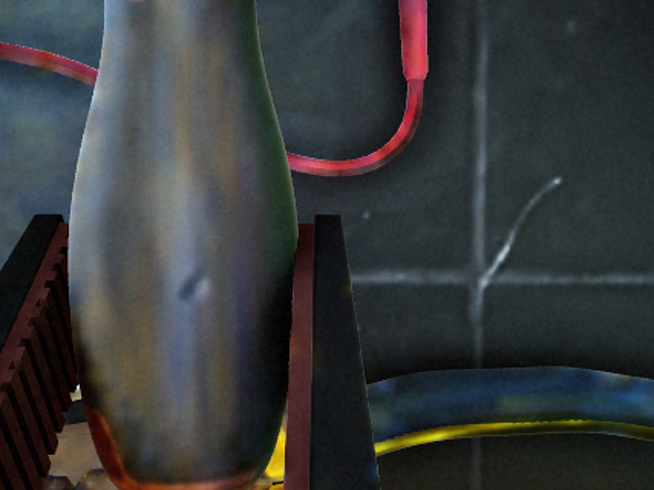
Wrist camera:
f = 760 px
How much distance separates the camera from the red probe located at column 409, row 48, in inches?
7.6 in.
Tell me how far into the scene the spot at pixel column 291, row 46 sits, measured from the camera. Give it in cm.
19.6 cm.
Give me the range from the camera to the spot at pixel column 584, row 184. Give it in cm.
20.6 cm.
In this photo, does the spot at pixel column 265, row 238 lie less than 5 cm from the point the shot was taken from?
Nope.
